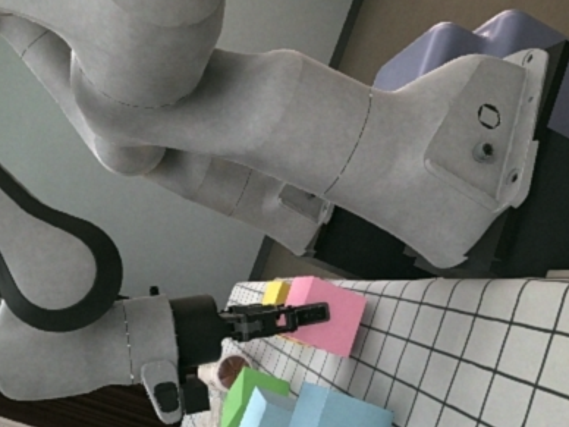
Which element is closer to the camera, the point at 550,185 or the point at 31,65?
the point at 550,185

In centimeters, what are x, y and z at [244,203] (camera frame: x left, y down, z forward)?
(6.5, -1.7, 100.8)

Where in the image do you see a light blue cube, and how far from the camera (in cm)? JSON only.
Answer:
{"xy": [320, 418], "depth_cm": 54.9}

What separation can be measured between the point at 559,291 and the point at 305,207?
0.604 metres

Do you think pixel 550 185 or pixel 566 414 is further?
pixel 550 185

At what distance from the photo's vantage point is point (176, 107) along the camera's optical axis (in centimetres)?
53.5

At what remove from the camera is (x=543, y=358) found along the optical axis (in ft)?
1.380

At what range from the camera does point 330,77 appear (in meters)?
0.526

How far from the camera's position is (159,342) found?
24.48 inches

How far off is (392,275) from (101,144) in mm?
509

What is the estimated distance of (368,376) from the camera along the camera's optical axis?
648 mm

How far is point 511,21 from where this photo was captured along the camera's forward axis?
31.69 inches

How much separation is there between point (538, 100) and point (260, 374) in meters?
0.518

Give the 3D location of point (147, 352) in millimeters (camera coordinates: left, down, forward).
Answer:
(136, 138, 619)

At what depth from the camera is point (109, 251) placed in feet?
1.783

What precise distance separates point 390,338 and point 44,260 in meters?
0.341

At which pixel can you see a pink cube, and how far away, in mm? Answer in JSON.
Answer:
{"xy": [349, 316], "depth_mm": 693}

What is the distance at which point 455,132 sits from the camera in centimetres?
53.1

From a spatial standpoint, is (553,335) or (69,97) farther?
(69,97)
